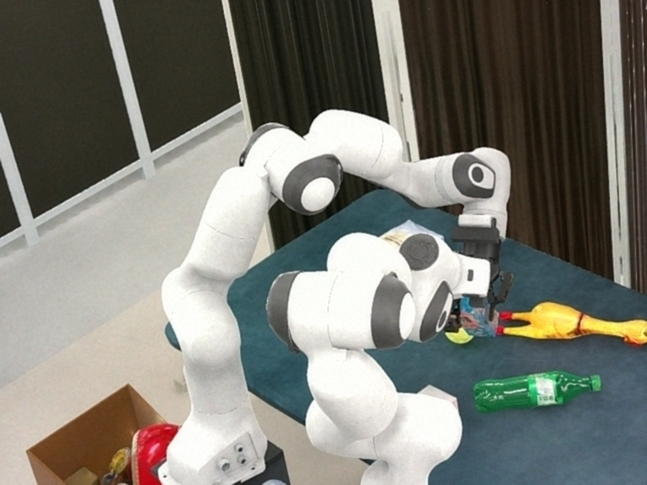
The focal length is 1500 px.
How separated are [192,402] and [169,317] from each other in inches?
7.53

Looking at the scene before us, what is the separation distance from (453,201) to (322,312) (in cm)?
84.4

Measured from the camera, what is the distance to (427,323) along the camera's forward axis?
2.515 meters

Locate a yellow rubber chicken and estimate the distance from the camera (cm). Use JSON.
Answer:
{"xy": [547, 321], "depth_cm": 307.9}

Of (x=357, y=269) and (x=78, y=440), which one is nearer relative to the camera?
(x=357, y=269)

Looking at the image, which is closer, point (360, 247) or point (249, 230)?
point (360, 247)

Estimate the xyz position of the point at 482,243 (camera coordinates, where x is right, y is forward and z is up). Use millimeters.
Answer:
(310, 2927, -2)

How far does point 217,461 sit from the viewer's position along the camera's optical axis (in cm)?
285.4

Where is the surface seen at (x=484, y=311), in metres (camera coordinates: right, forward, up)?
(0.312, 2.900, -0.133)

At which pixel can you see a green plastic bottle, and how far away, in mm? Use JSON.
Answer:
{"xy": [524, 387], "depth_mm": 2905}

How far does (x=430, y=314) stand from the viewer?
251.4cm

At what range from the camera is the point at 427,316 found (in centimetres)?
251.2

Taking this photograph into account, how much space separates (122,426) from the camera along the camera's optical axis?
381.7cm

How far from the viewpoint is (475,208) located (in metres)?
2.945

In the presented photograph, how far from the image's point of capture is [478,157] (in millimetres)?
2939

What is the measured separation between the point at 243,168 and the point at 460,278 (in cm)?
43.0

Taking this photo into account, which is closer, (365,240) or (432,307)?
(365,240)

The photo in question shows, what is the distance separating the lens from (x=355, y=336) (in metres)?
2.141

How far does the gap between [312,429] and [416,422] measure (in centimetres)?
17.5
